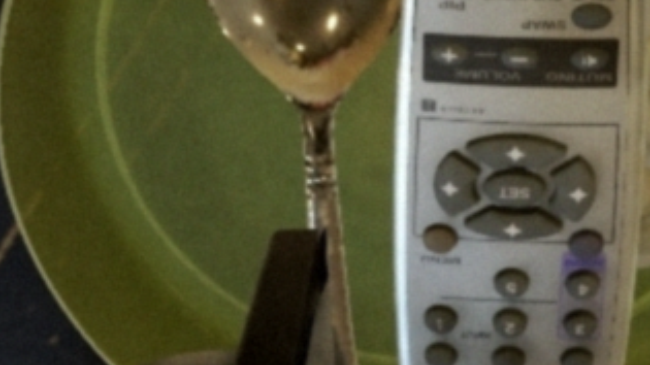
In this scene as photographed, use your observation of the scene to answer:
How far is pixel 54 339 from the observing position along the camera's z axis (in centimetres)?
29.5

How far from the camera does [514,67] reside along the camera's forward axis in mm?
214

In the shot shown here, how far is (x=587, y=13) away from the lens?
0.678 feet

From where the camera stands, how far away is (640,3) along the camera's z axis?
207 mm

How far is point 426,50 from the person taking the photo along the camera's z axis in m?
0.216

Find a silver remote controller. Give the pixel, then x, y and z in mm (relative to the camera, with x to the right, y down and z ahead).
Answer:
(506, 238), at (35, 11, 234)

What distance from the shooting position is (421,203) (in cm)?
23.6

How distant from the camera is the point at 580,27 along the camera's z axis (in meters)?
0.209
